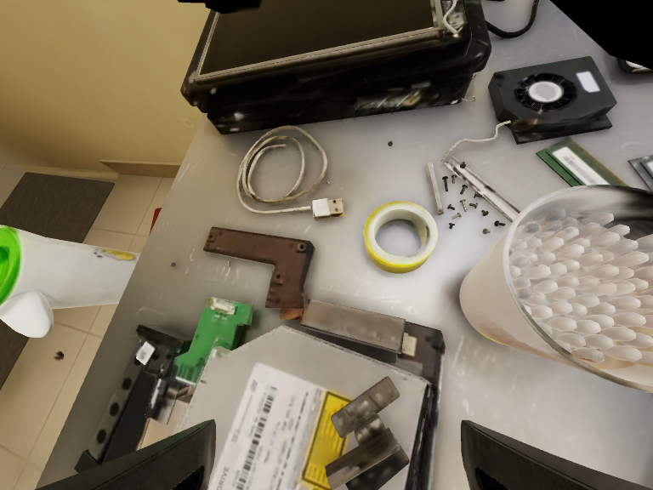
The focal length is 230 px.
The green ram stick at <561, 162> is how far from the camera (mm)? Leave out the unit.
173
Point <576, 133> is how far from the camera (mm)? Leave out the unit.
179
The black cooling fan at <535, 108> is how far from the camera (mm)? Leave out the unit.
186
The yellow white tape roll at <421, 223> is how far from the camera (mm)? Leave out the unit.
164
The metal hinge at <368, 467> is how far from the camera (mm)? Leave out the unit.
118
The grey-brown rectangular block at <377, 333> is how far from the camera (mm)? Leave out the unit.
138
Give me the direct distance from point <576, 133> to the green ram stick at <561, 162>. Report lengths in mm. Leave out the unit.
30
